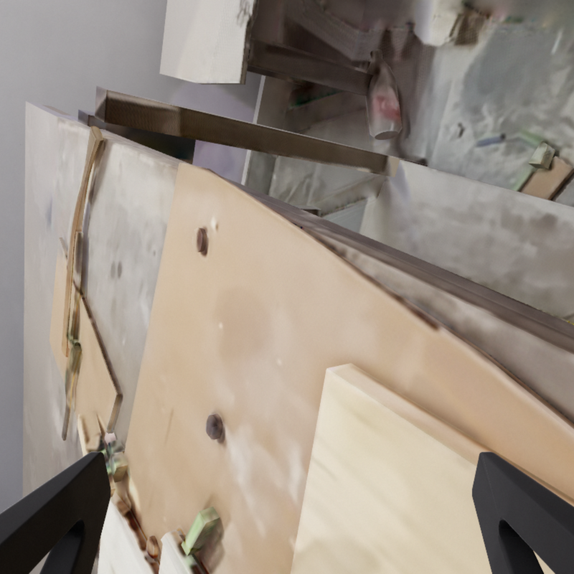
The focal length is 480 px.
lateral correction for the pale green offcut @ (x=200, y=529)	left
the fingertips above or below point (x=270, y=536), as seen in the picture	above
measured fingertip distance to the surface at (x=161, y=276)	34 centimetres
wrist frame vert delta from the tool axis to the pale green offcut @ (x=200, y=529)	23 centimetres down
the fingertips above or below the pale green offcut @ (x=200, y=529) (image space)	above
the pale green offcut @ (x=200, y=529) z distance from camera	37 centimetres
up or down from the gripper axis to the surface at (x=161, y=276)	down
